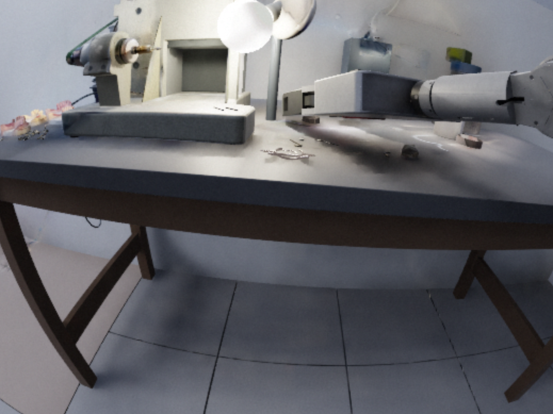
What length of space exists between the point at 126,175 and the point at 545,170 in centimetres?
70.3

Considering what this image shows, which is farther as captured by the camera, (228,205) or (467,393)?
(467,393)

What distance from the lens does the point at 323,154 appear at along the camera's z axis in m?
0.37

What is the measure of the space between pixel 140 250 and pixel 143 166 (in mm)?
883

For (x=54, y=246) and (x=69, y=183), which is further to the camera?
(x=54, y=246)

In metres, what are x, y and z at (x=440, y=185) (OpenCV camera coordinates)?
(0.184, -0.022, 0.303)

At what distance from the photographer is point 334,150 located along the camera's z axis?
1.297ft

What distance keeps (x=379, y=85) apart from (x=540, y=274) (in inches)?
61.50

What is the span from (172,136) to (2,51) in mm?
1314

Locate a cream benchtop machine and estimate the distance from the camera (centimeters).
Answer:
(194,84), 59.6 centimeters

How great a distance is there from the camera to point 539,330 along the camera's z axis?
2.734ft

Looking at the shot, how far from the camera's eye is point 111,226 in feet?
3.72

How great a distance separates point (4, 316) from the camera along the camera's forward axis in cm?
79.4

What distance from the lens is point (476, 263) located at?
3.177ft

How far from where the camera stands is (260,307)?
106.3 cm

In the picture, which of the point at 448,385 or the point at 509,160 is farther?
the point at 448,385

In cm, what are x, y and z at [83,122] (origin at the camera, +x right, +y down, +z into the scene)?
(-30.1, -12.2, 38.7)

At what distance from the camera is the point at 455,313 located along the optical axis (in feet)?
3.29
